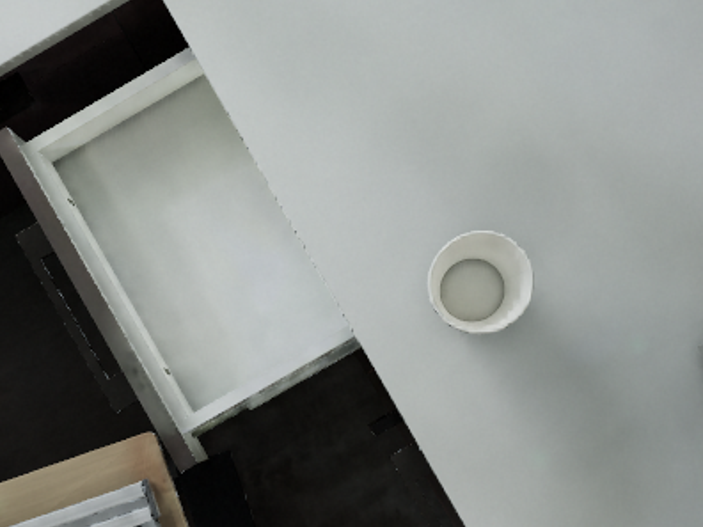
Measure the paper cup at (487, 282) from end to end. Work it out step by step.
Actual span: about 9.0 cm
Edge pixels: (427, 282), (533, 282)
Span in pixels = 533 - 427 = 106 px
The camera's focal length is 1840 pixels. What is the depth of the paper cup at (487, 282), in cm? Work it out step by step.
Depth = focal length * actual span / span in pixels = 1840 * 9.0 / 106 = 156.2 cm
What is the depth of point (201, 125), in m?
1.87
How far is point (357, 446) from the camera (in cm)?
256.3
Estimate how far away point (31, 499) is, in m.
1.75
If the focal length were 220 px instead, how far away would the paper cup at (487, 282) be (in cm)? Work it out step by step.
Depth = focal length * actual span / span in pixels = 220 * 9.0 / 106 = 18.7 cm
